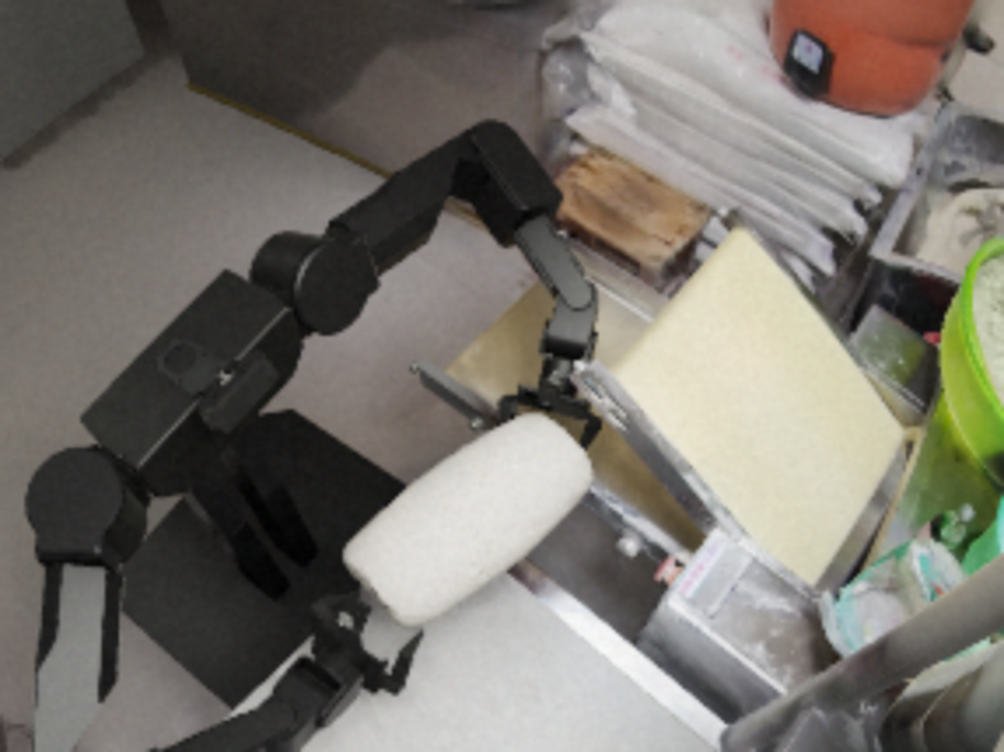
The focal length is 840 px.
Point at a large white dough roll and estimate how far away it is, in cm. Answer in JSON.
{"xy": [505, 508], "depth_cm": 102.8}
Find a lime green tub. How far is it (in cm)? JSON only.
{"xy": [974, 410], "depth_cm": 87.4}
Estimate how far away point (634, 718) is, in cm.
100.3
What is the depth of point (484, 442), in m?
1.086
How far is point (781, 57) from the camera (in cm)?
149.3
